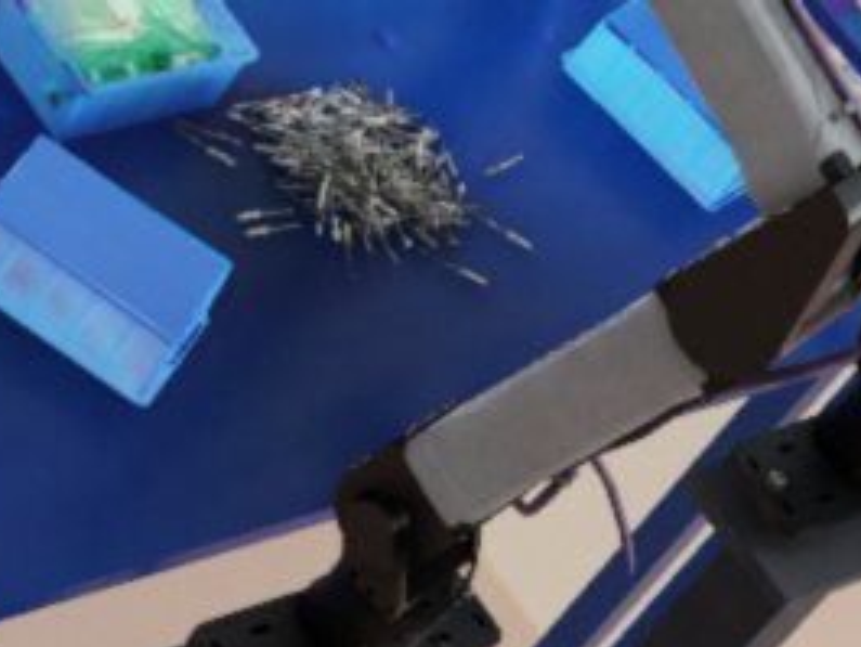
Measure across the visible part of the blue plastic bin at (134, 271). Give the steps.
Actual size ≈ 10.2 cm
Edges: (39, 336), (135, 198)
Size in pixels = √((135 − 39)² + (336 − 198)²) = 168 px
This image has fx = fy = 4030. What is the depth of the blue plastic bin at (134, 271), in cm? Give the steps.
Depth = focal length × actual size / size in pixels = 4030 × 10.2 / 168 = 244.7 cm
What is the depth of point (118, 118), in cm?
242.9
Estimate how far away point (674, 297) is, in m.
1.940
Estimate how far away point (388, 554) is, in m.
2.110
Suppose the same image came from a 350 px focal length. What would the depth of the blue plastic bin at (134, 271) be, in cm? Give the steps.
Depth = focal length × actual size / size in pixels = 350 × 10.2 / 168 = 21.2 cm
